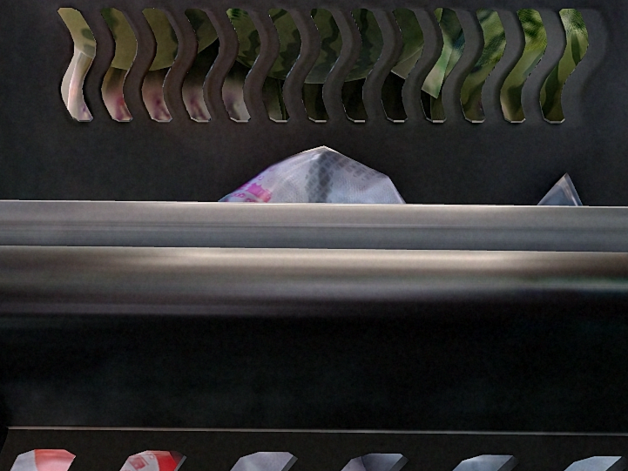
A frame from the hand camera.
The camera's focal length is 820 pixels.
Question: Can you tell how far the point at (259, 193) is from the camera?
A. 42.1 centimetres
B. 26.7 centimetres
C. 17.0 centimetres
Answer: A

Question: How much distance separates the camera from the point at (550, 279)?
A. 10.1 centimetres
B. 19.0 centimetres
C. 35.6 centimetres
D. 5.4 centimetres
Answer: A

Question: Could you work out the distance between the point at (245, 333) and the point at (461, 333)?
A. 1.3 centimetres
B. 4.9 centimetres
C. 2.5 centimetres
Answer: C

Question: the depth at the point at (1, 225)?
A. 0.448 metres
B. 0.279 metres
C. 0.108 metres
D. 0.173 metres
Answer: C

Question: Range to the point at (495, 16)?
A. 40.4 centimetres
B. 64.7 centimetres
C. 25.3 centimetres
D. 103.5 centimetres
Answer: B

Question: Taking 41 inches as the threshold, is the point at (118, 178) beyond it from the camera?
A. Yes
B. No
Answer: B

